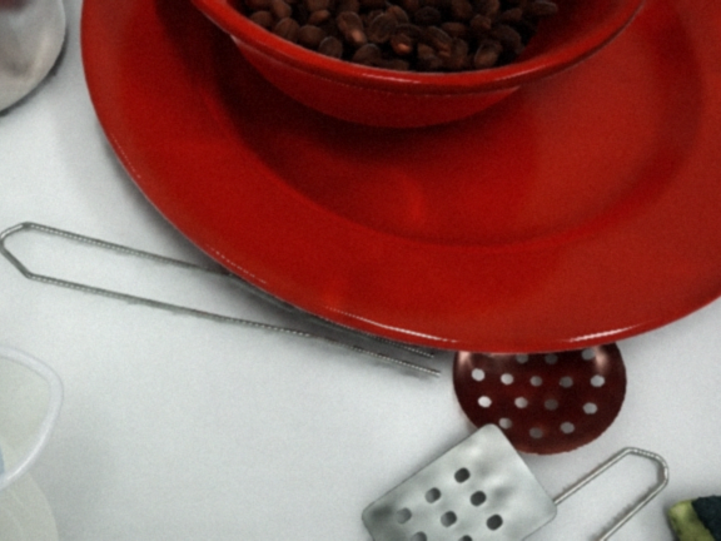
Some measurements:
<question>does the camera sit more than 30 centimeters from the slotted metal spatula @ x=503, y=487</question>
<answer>no</answer>
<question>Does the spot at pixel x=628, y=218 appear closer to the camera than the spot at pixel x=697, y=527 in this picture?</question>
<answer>no</answer>
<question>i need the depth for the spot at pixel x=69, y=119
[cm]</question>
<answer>The estimated depth of the spot at pixel x=69, y=119 from the camera is 23.3 centimeters.</answer>
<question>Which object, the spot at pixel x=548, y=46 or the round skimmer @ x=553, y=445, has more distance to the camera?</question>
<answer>From the camera's viewpoint, the farther of the spot at pixel x=548, y=46 and the round skimmer @ x=553, y=445 is the spot at pixel x=548, y=46.</answer>
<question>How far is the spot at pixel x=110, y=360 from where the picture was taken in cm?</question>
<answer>Relative to the camera, the spot at pixel x=110, y=360 sits at a depth of 19.5 centimeters.</answer>
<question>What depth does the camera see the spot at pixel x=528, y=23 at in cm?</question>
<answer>Measured from the camera, the spot at pixel x=528, y=23 is 23.2 centimeters away.</answer>
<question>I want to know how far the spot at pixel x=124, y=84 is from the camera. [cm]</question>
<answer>The spot at pixel x=124, y=84 is at a depth of 21.3 centimeters.</answer>
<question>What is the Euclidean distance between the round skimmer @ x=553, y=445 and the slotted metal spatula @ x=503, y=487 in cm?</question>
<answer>Straight-line distance, the round skimmer @ x=553, y=445 to the slotted metal spatula @ x=503, y=487: 1.9 centimeters.</answer>
